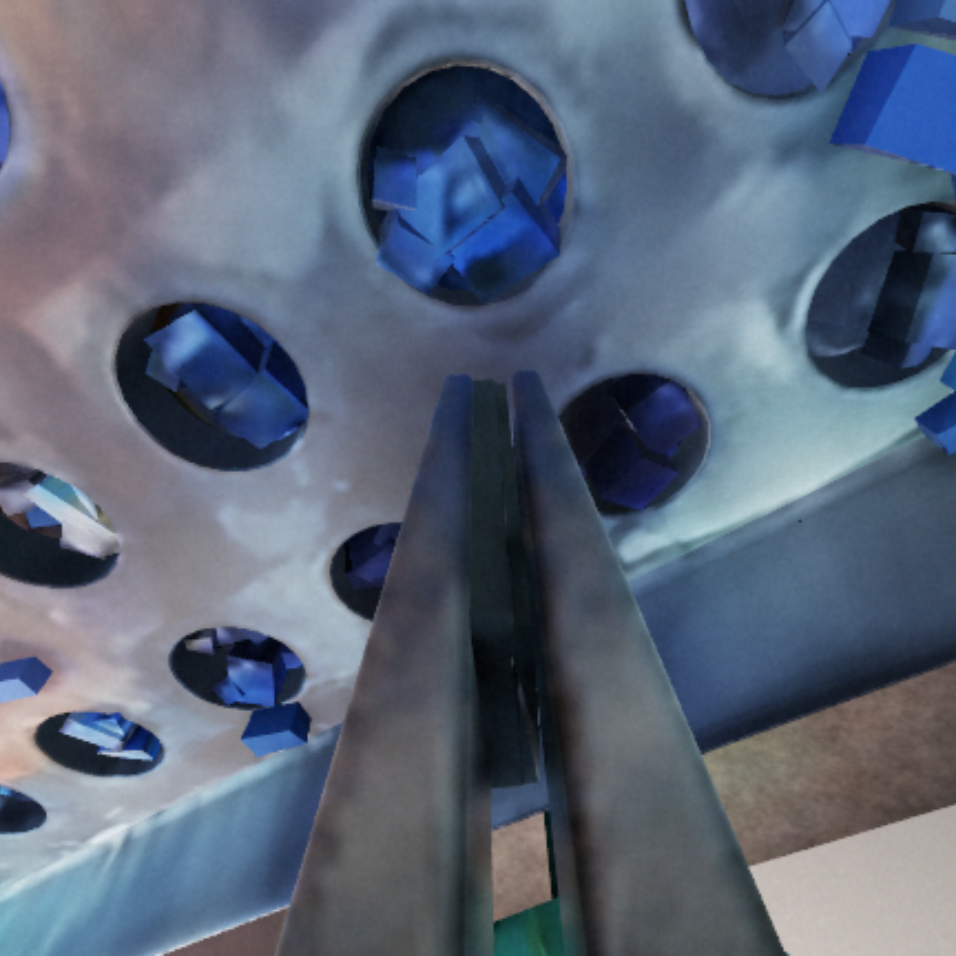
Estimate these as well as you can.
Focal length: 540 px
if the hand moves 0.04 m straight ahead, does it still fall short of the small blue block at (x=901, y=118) no
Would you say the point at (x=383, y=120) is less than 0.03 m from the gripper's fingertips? no
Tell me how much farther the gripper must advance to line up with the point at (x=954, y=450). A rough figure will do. I'd say 0.02 m.
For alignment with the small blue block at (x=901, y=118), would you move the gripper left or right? Confirmed: right.
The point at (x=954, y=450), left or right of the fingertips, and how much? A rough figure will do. Looks like 0.09 m to the right.
